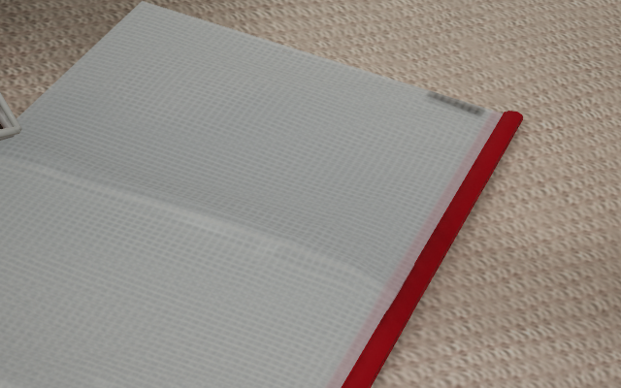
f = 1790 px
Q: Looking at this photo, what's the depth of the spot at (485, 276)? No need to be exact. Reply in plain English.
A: The distance from the camera to the spot at (485, 276) comes out to 32 in.
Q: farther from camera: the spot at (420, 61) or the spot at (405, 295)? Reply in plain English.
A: Depth comparison of the spot at (420, 61) and the spot at (405, 295): the farther is the spot at (420, 61).
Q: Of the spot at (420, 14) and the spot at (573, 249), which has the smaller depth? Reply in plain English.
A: Measured from the camera, the closer of the spot at (420, 14) and the spot at (573, 249) is the spot at (573, 249).
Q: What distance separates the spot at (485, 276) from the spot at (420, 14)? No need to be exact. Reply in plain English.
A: The straight-line distance between the spot at (485, 276) and the spot at (420, 14) is 10 in.
